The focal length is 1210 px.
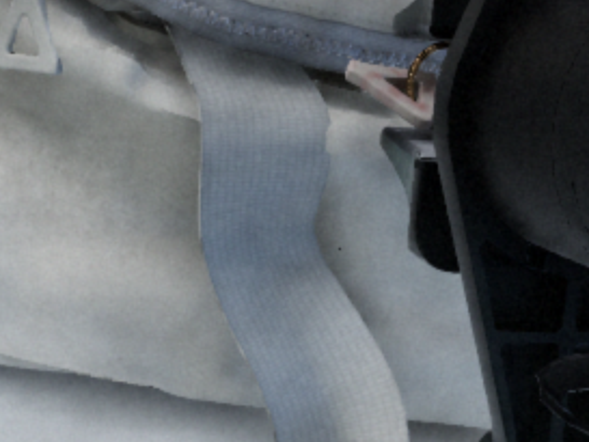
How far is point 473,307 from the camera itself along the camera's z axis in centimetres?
24.6

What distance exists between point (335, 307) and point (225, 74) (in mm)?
71

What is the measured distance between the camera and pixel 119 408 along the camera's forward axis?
35.2 centimetres

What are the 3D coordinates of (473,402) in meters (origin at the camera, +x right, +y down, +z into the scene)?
(0.055, 0.056, 0.375)

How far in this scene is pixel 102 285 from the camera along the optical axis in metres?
0.34

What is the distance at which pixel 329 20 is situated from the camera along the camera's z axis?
1.082 ft

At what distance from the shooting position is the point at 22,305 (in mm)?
339

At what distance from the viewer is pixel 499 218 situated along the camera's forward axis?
24.1cm

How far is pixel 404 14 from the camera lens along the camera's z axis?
30.5 centimetres

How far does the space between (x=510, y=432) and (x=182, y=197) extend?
130 millimetres

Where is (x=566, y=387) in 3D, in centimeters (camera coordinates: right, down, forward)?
(4.8, 2.9, 21.5)

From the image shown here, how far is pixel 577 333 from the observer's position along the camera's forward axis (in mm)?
251

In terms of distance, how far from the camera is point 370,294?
35.7cm

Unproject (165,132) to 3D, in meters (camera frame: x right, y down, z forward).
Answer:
(-0.035, -0.024, 0.327)
